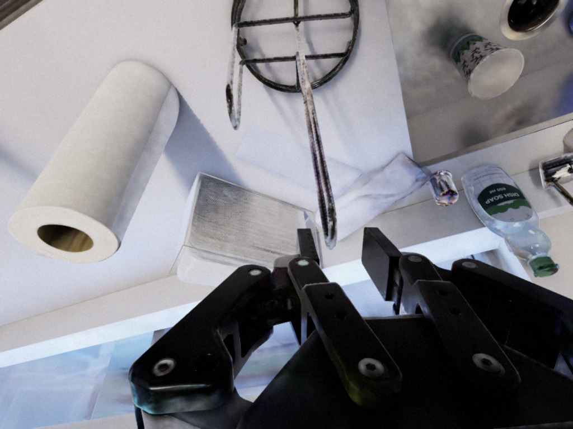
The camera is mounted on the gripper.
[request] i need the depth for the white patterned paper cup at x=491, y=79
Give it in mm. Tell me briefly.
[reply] Approximately 587 mm.
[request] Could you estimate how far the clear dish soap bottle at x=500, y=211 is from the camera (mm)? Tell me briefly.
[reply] 541 mm from the camera.
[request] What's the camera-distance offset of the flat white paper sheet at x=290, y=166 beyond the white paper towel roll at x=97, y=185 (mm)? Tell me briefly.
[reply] 307 mm.
